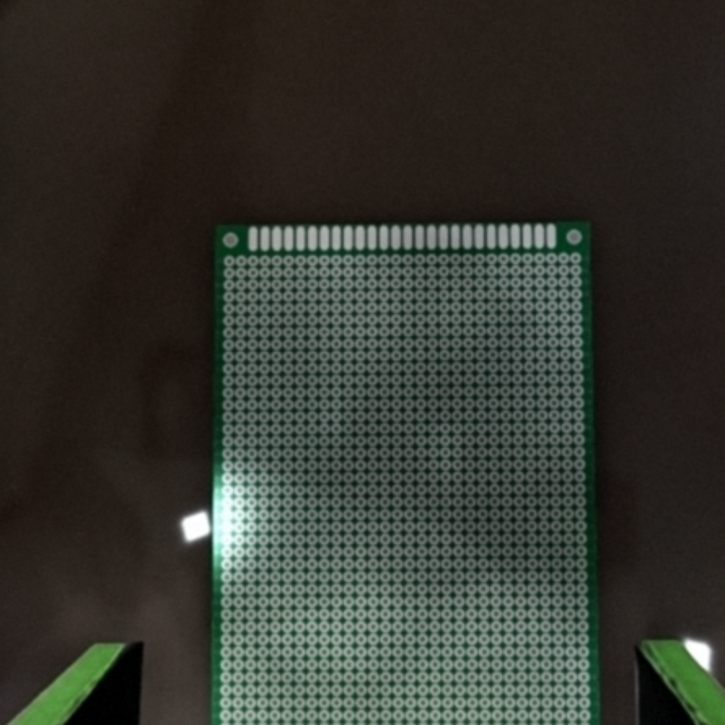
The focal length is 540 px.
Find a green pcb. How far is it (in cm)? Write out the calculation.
Position in the image: (430, 455)
Endpoints: (213, 501), (594, 501)
Span in pixels = 594 − 213 = 381 px
True span ≈ 8.0 cm
Distance from the camera = focal length × true span / span in pixels = 540 × 8.0 / 381 = 11.3 cm
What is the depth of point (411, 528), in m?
0.114
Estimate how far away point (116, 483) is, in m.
0.117
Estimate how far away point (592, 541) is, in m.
0.113
